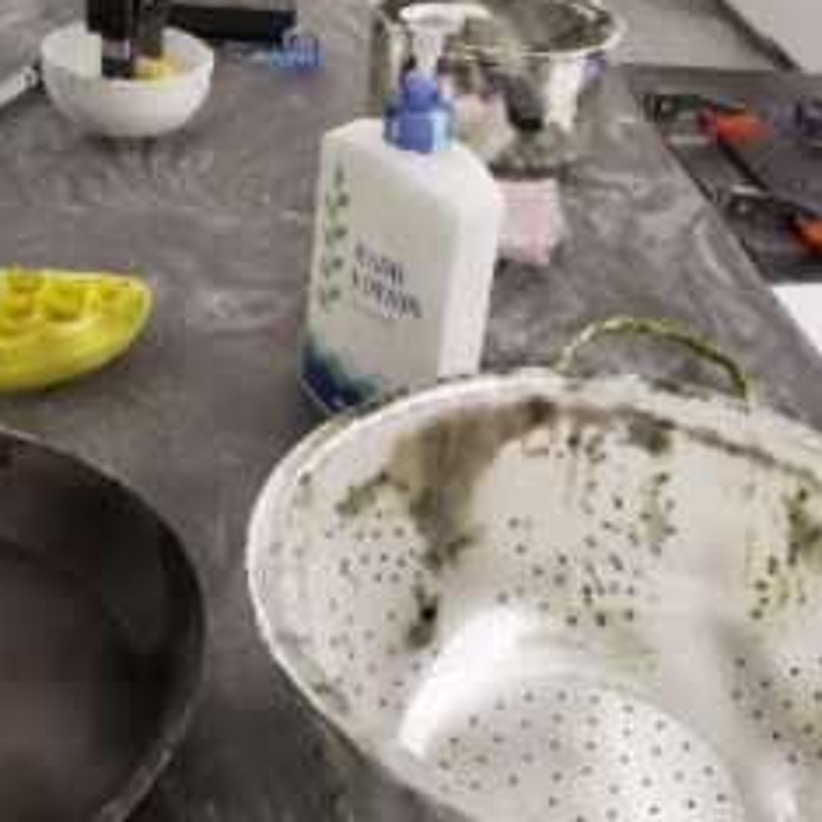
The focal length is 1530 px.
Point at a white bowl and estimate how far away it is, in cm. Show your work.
Position in the image: (99, 106)
Edges: (45, 78), (209, 84)
Span in pixels = √((209 - 45)² + (84 - 78)²) = 164 px
Real span ≈ 10.5 cm
Distance from the camera = focal length · real span / span in pixels = 1530 · 10.5 / 164 = 98.0 cm
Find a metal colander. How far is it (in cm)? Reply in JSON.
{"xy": [610, 543], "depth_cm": 60.5}
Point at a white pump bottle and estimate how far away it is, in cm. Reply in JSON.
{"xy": [438, 232], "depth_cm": 66.3}
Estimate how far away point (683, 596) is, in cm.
59.9
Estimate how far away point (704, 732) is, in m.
0.571
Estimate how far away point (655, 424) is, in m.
0.592
